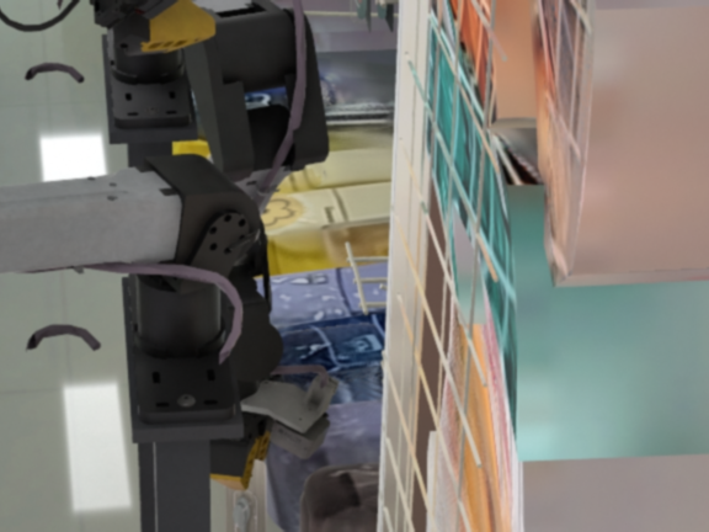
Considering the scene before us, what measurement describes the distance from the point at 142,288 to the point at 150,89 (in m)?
0.439

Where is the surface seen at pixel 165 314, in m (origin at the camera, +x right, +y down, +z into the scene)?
(-0.139, 0.036, 1.547)

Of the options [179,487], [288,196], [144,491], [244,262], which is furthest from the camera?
[288,196]

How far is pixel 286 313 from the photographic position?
2.358 m

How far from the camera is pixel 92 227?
1.474 meters

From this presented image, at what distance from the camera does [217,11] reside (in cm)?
170.5

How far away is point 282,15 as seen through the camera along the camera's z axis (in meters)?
1.679

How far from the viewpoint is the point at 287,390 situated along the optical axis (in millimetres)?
1927

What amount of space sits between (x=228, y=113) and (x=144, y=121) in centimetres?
26.2

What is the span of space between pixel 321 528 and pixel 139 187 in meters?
0.657

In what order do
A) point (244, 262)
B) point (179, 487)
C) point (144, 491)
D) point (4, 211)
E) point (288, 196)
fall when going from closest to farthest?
1. point (4, 211)
2. point (179, 487)
3. point (244, 262)
4. point (144, 491)
5. point (288, 196)

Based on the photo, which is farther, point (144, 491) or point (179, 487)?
point (144, 491)

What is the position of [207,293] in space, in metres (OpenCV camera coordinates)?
(-0.108, 0.020, 1.549)

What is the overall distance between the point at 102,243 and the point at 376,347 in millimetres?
841

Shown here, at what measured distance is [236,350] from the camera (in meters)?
1.824

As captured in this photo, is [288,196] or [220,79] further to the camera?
[288,196]

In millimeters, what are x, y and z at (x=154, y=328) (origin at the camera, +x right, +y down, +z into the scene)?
(-148, 46, 1557)

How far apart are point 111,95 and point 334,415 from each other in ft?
1.445

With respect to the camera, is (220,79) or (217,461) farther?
(217,461)

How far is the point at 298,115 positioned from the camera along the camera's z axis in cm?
166.8

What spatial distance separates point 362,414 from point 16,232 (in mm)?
808

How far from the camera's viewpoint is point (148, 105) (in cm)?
192.0

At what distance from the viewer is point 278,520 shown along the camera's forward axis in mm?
2192
